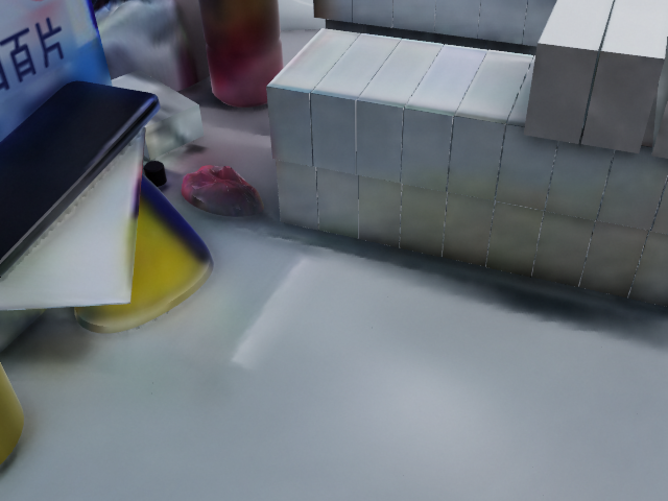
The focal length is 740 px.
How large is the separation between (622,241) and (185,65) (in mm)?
412

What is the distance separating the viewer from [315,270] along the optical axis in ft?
1.54

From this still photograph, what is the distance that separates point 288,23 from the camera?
2.467 ft

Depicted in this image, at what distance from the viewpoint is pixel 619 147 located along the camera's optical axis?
376 millimetres

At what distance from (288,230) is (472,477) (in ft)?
0.71

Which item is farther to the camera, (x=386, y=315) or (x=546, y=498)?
(x=386, y=315)

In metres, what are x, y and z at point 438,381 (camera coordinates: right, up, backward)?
(0.057, -0.071, -0.397)

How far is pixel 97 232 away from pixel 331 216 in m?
0.15

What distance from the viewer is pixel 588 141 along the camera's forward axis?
0.38 meters

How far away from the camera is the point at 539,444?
1.195ft

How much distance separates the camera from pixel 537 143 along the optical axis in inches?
15.75

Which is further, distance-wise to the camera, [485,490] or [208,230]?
[208,230]

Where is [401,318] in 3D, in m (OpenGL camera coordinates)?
(0.040, -0.040, -0.434)

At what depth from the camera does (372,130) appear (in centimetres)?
43.4

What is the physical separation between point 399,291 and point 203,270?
0.406 feet

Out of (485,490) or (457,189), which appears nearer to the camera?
(485,490)

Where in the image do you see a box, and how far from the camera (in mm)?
(340,118), 437 mm

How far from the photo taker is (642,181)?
1.282 ft
